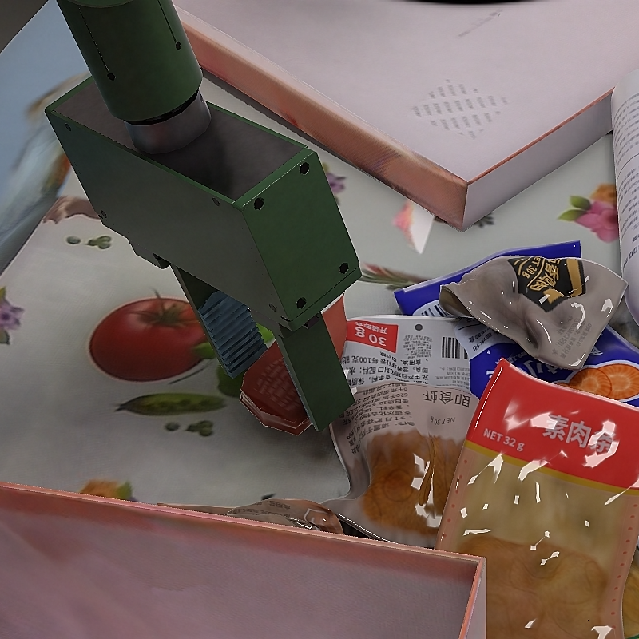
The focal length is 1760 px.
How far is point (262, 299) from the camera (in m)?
0.76
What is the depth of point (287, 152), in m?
0.73
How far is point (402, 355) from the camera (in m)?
0.90
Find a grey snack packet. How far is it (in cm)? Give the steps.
Pixel: (574, 309)
Edges: (480, 265), (603, 329)
Size in pixels = sqrt((603 - 480)**2 + (329 - 265)**2) = 139 px
Real size ~ 7.4 cm
Distance = focal length * real size / size in pixels = 1760 * 7.4 / 139 = 93.7 cm
